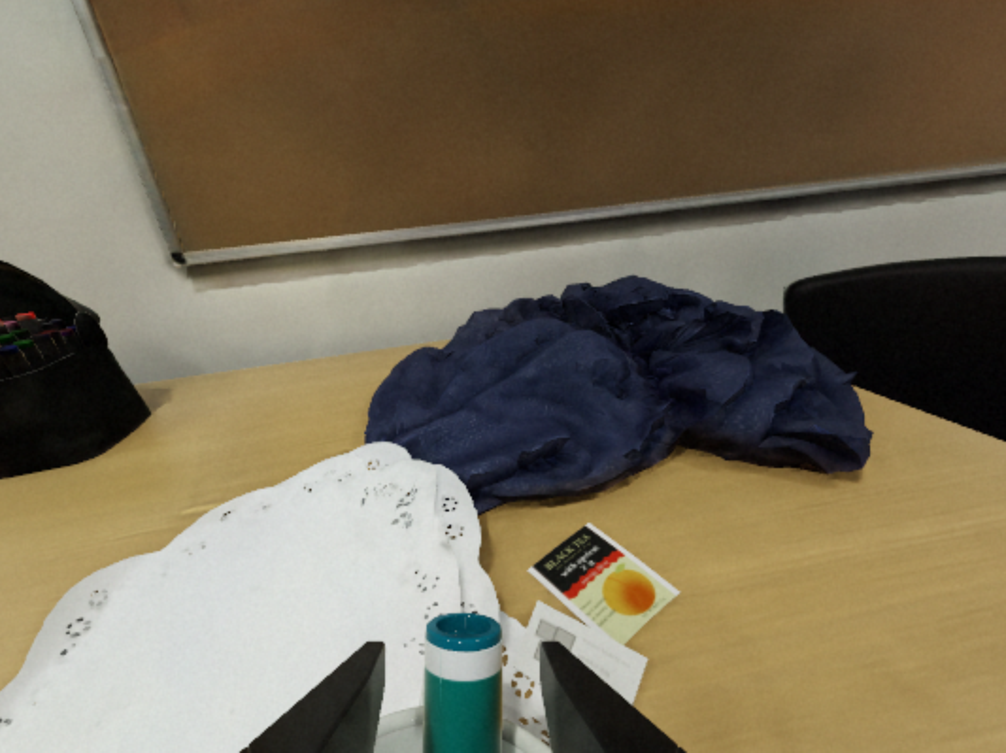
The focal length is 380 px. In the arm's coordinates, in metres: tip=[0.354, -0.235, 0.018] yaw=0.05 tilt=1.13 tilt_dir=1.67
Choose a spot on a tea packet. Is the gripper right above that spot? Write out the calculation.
Tea packet: pixel (595, 593)
Going straight down, the gripper lands at: (473, 735)
Gap right in the picture ≈ 0.064 m
Gap up in the picture ≈ 0.098 m
Picture right, in the arm's axes = (cos(yaw), sin(yaw)) = (cos(0.05), sin(0.05)) = (0.999, 0.050)
Picture up, in the arm's axes = (-sin(yaw), cos(yaw)) = (-0.050, 0.999)
Move = gap right · picture right + gap up · picture up = 0.064 · (0.999, 0.050) + 0.098 · (-0.050, 0.999) = (0.059, 0.101) m
New position = tip + move = (0.354, -0.235) + (0.059, 0.101) = (0.413, -0.134) m
Length of the move = √(0.059² + 0.101²) = 0.117 m
Lined up (within 0.02 m)? 0.117 ≥ 0.02, so no
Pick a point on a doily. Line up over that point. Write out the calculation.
Doily: pixel (478, 585)
Going straight down, the gripper lands at: (473, 735)
Gap right in the picture ≈ -0.001 m
Gap up in the picture ≈ 0.095 m
Picture right, in the arm's axes = (cos(yaw), sin(yaw)) = (cos(0.05), sin(0.05)) = (0.999, 0.050)
Picture up, in the arm's axes = (-sin(yaw), cos(yaw)) = (-0.050, 0.999)
Move = gap right · picture right + gap up · picture up = -0.001 · (0.999, 0.050) + 0.095 · (-0.050, 0.999) = (-0.006, 0.095) m
New position = tip + move = (0.354, -0.235) + (-0.006, 0.095) = (0.348, -0.140) m
Length of the move = √((-0.006)² + 0.095²) = 0.095 m
Lined up to begin with (within 0.02 m)? 0.095 ≥ 0.02, so no
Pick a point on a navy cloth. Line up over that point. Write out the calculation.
Navy cloth: pixel (603, 384)
Going straight down, the gripper lands at: (473, 735)
Gap right in the picture ≈ 0.120 m
Gap up in the picture ≈ 0.259 m
Picture right, in the arm's axes = (cos(yaw), sin(yaw)) = (cos(0.05), sin(0.05)) = (0.999, 0.050)
Picture up, in the arm's axes = (-sin(yaw), cos(yaw)) = (-0.050, 0.999)
Move = gap right · picture right + gap up · picture up = 0.120 · (0.999, 0.050) + 0.259 · (-0.050, 0.999) = (0.107, 0.265) m
New position = tip + move = (0.354, -0.235) + (0.107, 0.265) = (0.461, 0.030) m
Length of the move = √(0.107² + 0.265²) = 0.286 m
Lined up to begin with (within 0.02 m)? 0.286 ≥ 0.02, so no
